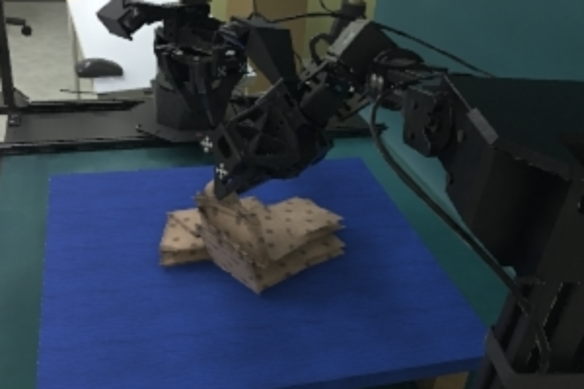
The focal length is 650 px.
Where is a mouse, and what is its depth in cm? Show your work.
Position in the image: (104, 69)
Opposite edges: (76, 68), (122, 68)
Size in pixels = 122 − 76 = 46 px
True size ≈ 10.1 cm
Depth = focal length × true size / size in pixels = 650 × 10.1 / 46 = 142.7 cm
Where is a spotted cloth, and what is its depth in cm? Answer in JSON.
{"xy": [240, 238], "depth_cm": 70.7}
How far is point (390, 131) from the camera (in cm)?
130.7
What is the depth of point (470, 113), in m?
0.250
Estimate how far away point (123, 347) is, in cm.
64.8
